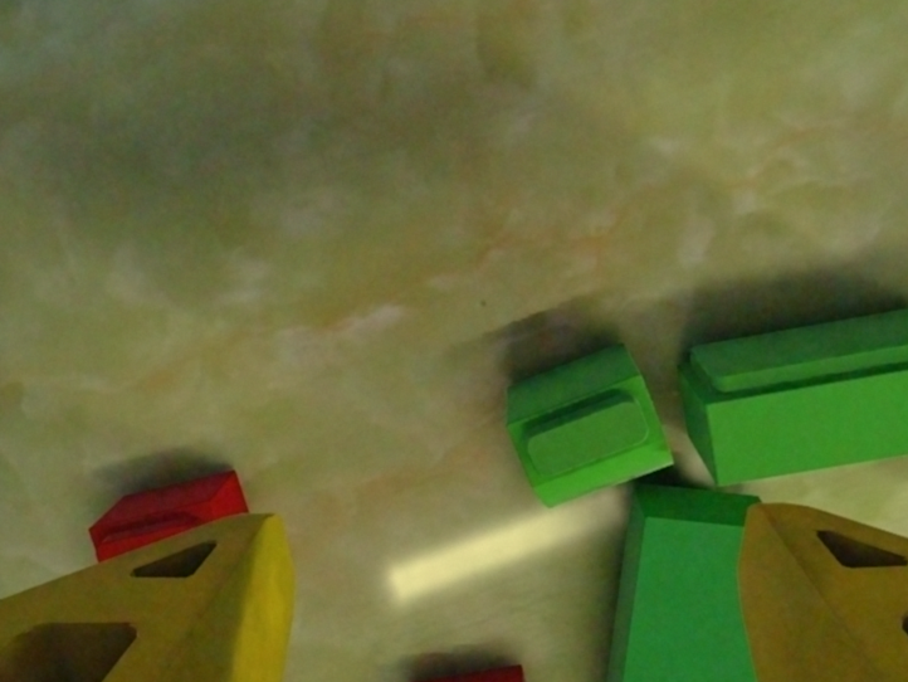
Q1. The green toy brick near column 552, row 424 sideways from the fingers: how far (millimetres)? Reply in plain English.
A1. From here, 10 mm right.

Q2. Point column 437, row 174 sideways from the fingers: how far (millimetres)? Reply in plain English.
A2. From here, 18 mm left.

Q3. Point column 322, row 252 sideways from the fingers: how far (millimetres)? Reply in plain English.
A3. From here, 47 mm left.

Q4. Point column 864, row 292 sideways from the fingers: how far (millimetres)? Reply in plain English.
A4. From here, 88 mm right.

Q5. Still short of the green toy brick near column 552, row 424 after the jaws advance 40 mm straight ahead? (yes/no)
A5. yes

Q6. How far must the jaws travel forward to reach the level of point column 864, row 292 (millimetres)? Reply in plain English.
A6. 112 mm in the pointing direction.

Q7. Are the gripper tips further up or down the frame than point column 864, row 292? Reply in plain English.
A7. The gripper tips are further down in the frame.

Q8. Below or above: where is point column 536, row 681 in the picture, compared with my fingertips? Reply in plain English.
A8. Point column 536, row 681 appears below the fingertips in the picture.

